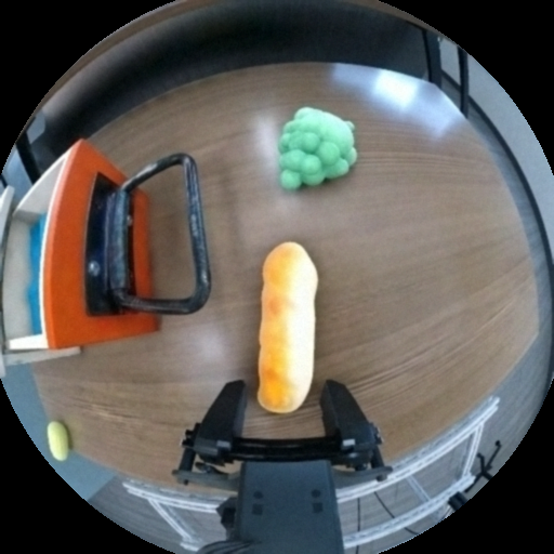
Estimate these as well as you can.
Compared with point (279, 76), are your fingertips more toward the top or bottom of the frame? Bottom
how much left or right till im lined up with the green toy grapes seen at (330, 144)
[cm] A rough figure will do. right 3
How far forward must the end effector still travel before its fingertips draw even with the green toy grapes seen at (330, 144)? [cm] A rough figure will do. 5
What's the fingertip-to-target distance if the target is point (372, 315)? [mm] 77
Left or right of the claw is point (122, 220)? left
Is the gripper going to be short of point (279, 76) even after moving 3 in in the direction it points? Yes
